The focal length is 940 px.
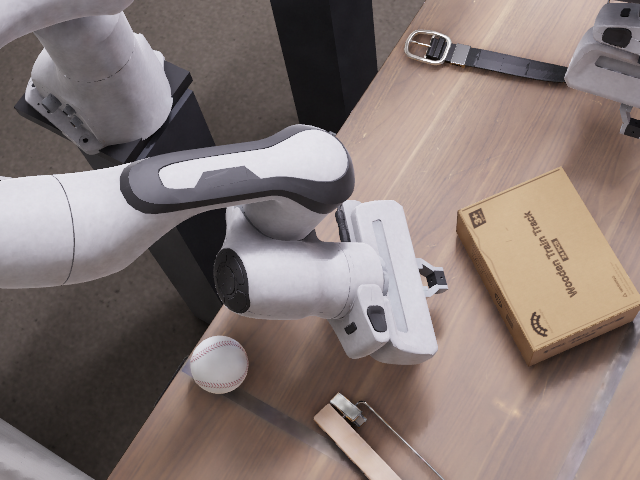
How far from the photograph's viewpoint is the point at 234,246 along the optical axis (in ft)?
3.295

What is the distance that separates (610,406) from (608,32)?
1.462ft

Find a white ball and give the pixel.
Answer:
(211, 359)

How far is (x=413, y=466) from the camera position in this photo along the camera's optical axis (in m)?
1.143

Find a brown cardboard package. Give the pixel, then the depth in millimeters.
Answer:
(568, 292), 1139 millimeters

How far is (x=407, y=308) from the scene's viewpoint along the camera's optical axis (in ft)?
3.596

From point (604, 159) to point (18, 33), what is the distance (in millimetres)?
766

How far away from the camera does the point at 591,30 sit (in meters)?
1.129

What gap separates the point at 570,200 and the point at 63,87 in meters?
0.688

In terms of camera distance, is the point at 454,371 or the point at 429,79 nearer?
the point at 454,371

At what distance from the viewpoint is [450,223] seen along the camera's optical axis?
1265mm

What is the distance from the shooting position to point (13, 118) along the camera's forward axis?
2453 mm

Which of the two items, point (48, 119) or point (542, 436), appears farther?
point (48, 119)

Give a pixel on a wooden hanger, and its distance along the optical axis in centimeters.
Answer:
[353, 440], 114.7 centimeters

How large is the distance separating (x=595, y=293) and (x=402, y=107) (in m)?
0.391

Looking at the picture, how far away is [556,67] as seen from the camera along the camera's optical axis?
4.387ft

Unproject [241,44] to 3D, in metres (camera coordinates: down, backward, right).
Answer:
(-0.512, -2.472, -0.206)

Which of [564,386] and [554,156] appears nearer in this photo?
[564,386]

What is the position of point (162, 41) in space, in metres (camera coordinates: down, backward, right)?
(-0.526, -2.502, -0.418)

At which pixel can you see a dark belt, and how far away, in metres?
(464, 55), 1.355 metres

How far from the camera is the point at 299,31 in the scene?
1.845 metres
